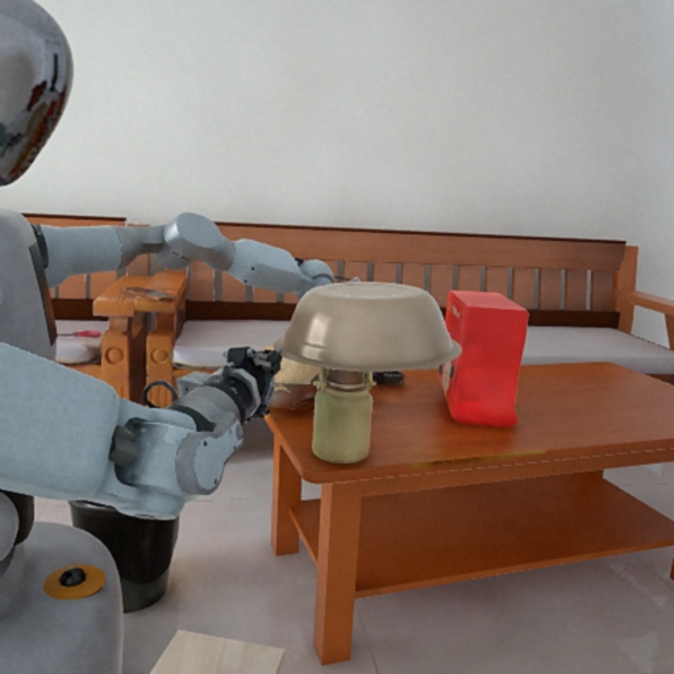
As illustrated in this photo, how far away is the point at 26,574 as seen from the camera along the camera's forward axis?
1025 mm

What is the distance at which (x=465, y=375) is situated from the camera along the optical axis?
52.33 inches

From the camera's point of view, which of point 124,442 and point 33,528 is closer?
point 124,442

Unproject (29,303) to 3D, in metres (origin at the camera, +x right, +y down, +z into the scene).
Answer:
(-0.411, -0.045, 0.840)

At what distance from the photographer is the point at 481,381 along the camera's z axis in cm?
132.7

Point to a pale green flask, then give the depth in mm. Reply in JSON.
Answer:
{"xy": [337, 425], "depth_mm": 1095}

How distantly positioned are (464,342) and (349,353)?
58.6cm

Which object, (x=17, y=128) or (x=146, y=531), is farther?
(x=146, y=531)

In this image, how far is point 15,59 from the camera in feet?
2.568

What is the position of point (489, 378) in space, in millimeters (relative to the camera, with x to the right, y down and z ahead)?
(320, 87, 1325)

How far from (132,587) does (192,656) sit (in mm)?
457

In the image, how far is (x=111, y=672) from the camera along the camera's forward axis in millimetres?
945

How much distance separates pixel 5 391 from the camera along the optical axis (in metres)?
0.458

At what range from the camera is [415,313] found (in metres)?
0.811

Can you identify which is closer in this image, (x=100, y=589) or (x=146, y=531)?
(x=100, y=589)

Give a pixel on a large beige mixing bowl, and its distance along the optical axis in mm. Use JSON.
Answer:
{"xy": [370, 329], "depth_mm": 789}

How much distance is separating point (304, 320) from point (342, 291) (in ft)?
0.251

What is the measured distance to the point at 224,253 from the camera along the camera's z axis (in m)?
1.351

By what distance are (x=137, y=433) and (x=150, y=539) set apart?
2.838ft
